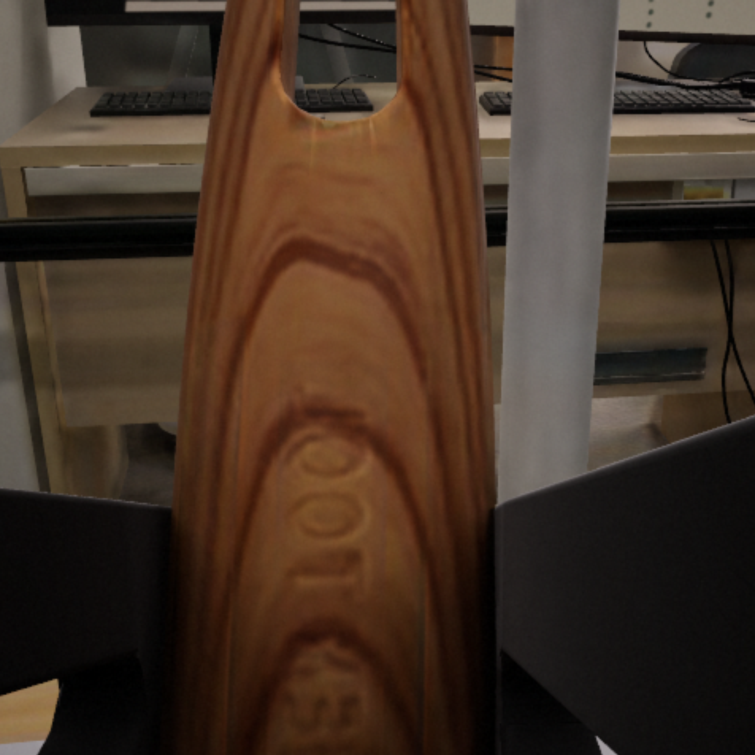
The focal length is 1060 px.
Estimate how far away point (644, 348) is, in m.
1.681
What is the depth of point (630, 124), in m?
1.577
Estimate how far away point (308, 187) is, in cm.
7.6
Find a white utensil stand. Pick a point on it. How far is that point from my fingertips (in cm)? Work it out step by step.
Where the fingertips would meet: pixel (343, 589), depth ~ 8.5 cm
White utensil stand: pixel (554, 364), depth ~ 20.7 cm
Ahead = object depth - fingertip depth = 20.7 - 8.5 = 12.2 cm
Right of the fingertips ~ 3.0 cm
Down from the fingertips ~ -2.0 cm
Total distance = sqrt(ahead**2 + right**2 + down**2) = sqrt(12.2**2 + 3.0**2 + (-2.0)**2) = 12.7 cm
